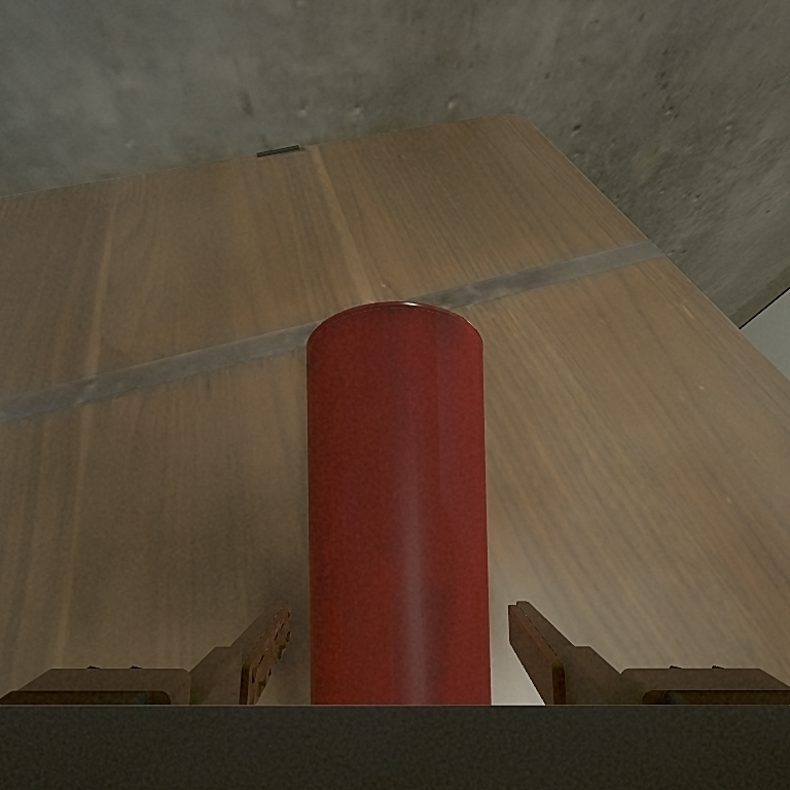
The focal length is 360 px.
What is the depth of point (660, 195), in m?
0.534
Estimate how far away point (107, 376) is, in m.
0.213
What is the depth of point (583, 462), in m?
0.186
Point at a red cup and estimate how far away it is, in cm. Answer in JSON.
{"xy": [423, 635], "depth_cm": 9.9}
